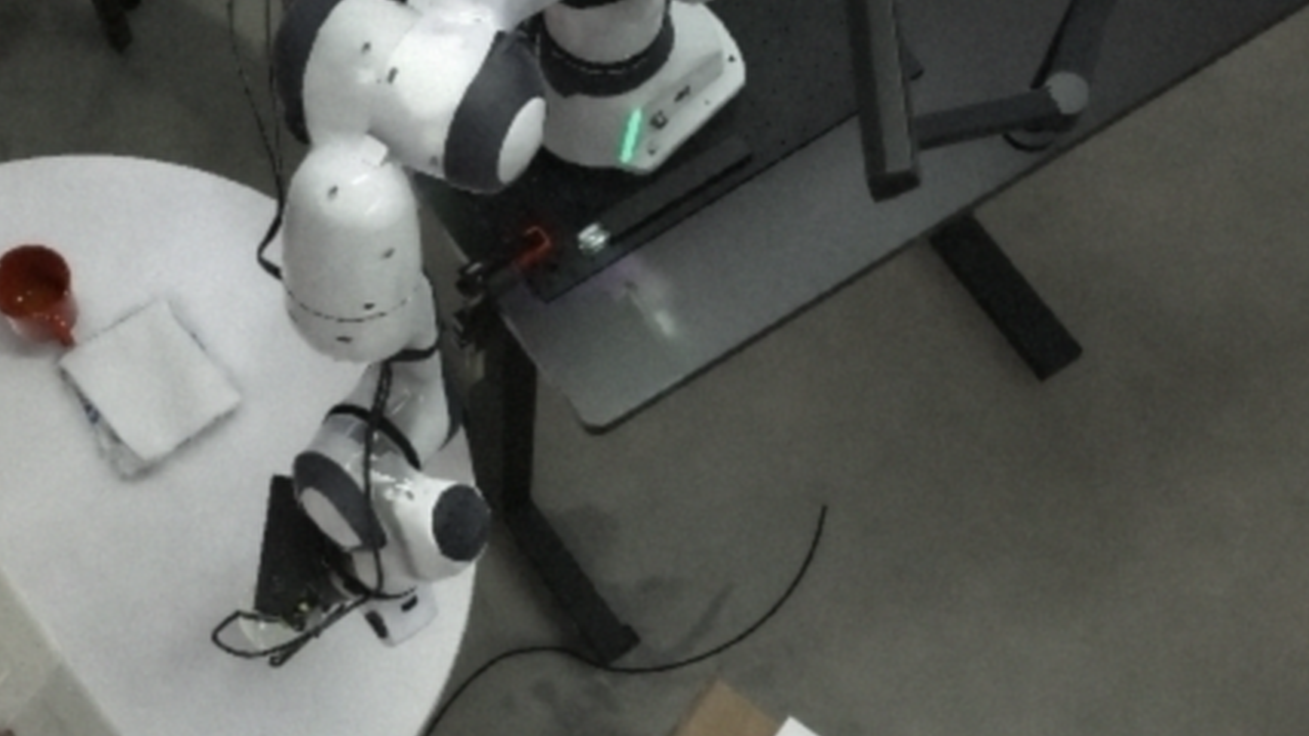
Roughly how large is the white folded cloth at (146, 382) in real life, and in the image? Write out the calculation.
Physical span ≈ 15.1 cm
Endpoints: (88, 421), (201, 346)
Apparent span = sqrt((201 - 88)^2 + (421 - 346)^2) = 136 px
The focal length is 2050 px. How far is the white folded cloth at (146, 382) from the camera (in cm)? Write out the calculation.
Distance from the camera = focal length * physical span / apparent span = 2050 * 15.1 / 136 = 227.6 cm
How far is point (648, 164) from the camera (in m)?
2.022
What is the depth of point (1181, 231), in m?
3.140
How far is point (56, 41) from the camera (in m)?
3.272
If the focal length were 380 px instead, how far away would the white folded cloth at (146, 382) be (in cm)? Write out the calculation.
Distance from the camera = focal length * physical span / apparent span = 380 * 15.1 / 136 = 42.2 cm
